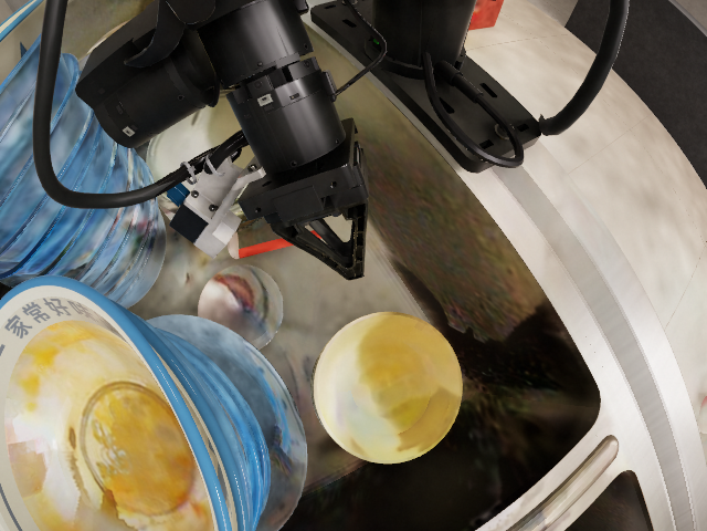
> how far point (478, 247) from the small yellowish bowl at (359, 376)
(Unit: inches) Answer in JSON.
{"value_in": 5.8}
> What's the camera depth reading for the small yellowish bowl at (359, 376)? (Unit: inches) Answer in JSON.
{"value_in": 10.3}
> Tell me the distance from the viewpoint to point (211, 251). (Unit: inches) Answer in JSON.
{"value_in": 8.9}
> Can you measure point (171, 268) to point (338, 356)? (Unit: inches) Answer in JSON.
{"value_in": 10.1}
> Which is nearer to us in this shot, point (338, 356) or point (162, 480)? Answer in JSON.
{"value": "point (162, 480)"}
> Distance of point (88, 509) from the lens? (Unit: inches) Answer in JSON.
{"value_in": 4.9}
> I'm wondering how far point (88, 509) is from point (211, 251). (Unit: inches) Answer in JSON.
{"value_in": 8.8}
